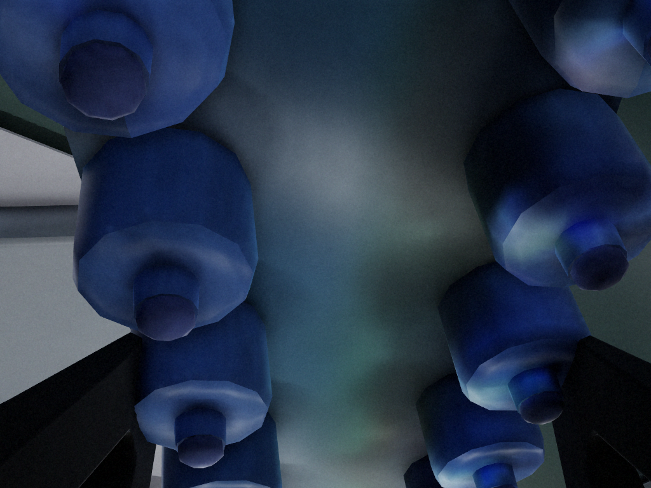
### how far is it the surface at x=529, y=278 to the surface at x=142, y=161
Roughly 4.5cm

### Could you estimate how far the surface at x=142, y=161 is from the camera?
Roughly 7.6cm

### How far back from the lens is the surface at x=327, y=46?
Roughly 7.5cm

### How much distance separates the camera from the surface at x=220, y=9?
Roughly 5.7cm

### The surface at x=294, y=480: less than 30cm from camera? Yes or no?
Yes

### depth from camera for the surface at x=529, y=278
Roughly 8.5cm

